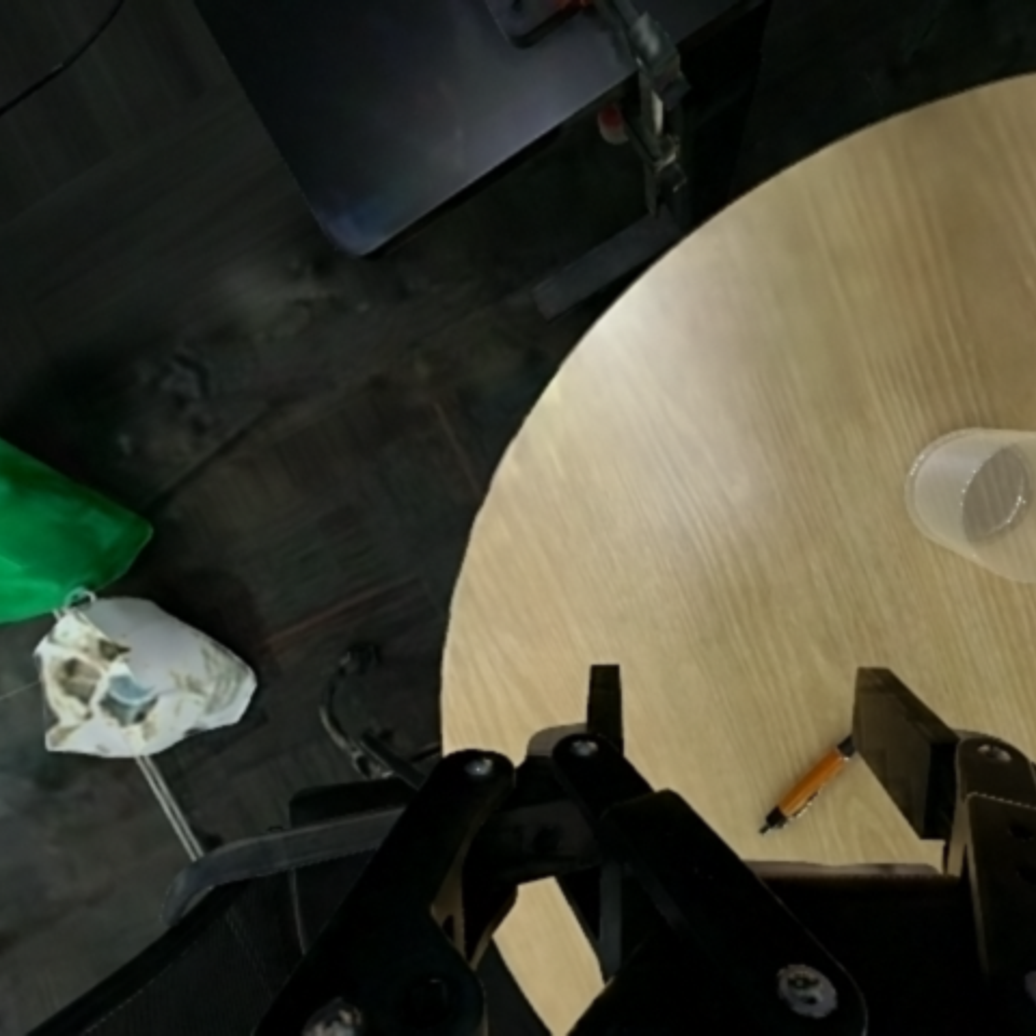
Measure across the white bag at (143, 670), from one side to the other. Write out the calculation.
Real span ≈ 31.0 cm
Opposite edges: (134, 757), (152, 602)
Span in the image = sqrt((152 - 134)^2 + (757 - 602)^2) = 156 px
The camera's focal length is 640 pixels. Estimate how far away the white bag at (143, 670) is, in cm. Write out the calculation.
Depth = focal length * real span / span in the image = 640 * 31.0 / 156 = 127.2 cm
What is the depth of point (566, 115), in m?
0.349
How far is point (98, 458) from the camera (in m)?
1.319
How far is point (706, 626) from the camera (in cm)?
46.7
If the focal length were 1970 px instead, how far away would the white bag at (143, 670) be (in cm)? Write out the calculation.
Depth = focal length * real span / span in the image = 1970 * 31.0 / 156 = 391.5 cm
